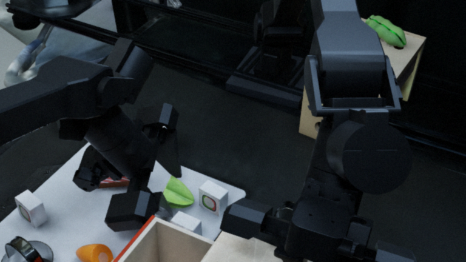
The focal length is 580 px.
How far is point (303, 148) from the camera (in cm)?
94.7
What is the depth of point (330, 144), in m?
0.500
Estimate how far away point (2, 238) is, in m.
0.781
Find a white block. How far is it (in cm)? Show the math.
Pixel: (33, 205)
Endpoints: (21, 193), (41, 224)
Apparent size = sqrt((41 - 21)^2 + (224 - 193)^2) = 37 px
Actual size ≈ 5.1 cm
Distance from the camera = focal length * actual size / apparent size = 580 * 5.1 / 37 = 79.9 cm
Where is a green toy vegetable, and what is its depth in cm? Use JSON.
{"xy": [394, 27], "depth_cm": 94.7}
